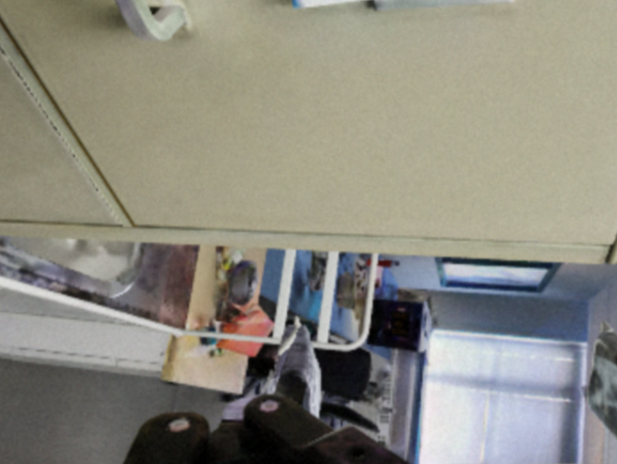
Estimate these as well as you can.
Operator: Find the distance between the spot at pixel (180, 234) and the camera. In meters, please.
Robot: about 0.362 meters
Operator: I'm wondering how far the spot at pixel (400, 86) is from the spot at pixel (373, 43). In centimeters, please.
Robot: about 2.2 centimeters
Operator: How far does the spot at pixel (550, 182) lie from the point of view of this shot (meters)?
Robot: about 0.252 meters
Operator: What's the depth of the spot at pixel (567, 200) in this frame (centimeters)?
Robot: about 25.6 centimeters
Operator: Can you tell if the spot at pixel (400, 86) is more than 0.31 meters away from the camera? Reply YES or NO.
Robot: NO
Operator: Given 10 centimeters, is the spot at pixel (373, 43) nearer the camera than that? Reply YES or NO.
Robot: NO
